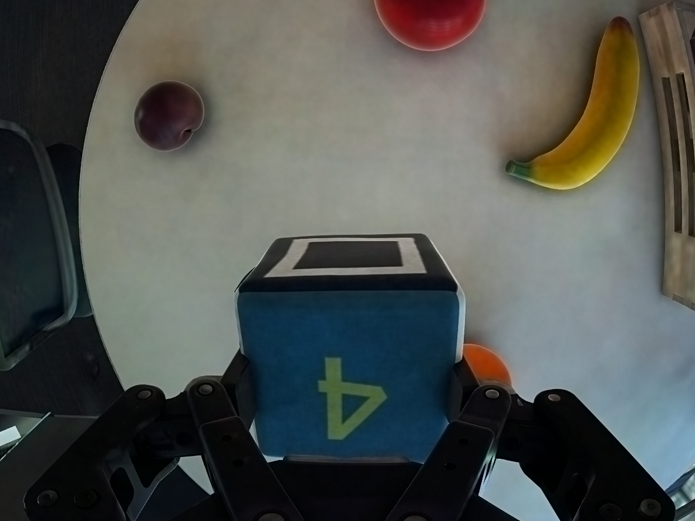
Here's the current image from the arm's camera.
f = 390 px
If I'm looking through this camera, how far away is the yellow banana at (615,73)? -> 0.22 m
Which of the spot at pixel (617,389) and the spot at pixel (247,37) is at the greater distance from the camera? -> The spot at pixel (617,389)
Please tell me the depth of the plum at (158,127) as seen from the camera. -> 0.23 m
